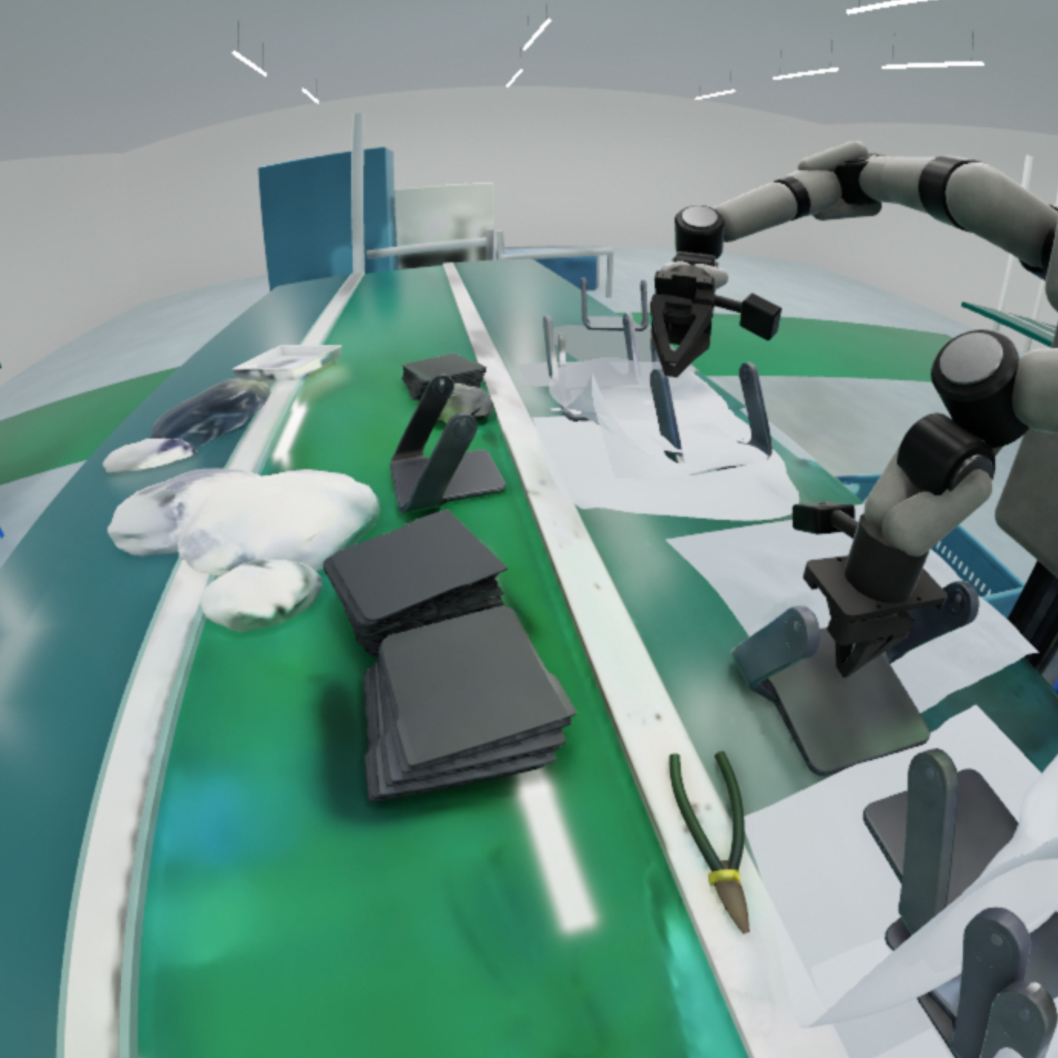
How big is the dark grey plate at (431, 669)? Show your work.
Real span ~ 12.6 cm
Opposite edges: (395, 702), (541, 660)
Apparent span = sqrt((541 - 395)**2 + (702 - 660)**2) = 152 px
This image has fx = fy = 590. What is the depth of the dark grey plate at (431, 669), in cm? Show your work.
Depth = focal length * real span / apparent span = 590 * 12.6 / 152 = 48.9 cm
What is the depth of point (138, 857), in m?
0.318
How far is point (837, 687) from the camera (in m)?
0.483
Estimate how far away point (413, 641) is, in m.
0.499
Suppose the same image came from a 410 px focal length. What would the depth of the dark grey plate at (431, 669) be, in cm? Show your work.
Depth = focal length * real span / apparent span = 410 * 12.6 / 152 = 34.0 cm
